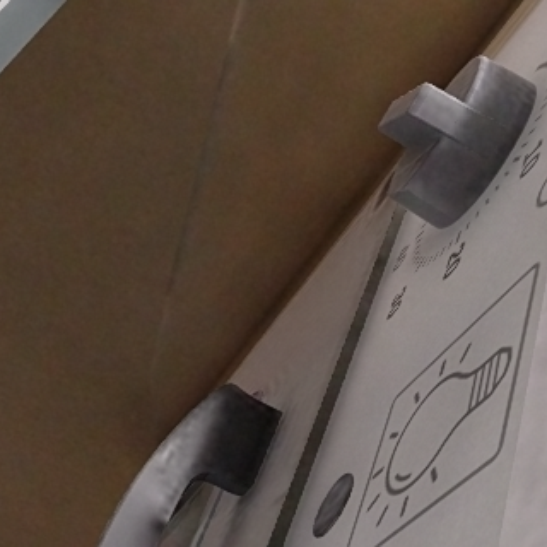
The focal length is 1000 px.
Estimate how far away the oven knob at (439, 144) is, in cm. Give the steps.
Real size ≈ 3.7 cm
Endpoints: (401, 205), (493, 61)
Apparent size = √((493 - 401)² + (205 - 61)²) = 171 px
Depth = focal length × real size / apparent size = 1000 × 3.7 / 171 = 21.6 cm
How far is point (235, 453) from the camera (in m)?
0.263
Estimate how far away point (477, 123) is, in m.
0.214
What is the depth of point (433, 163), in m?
0.218
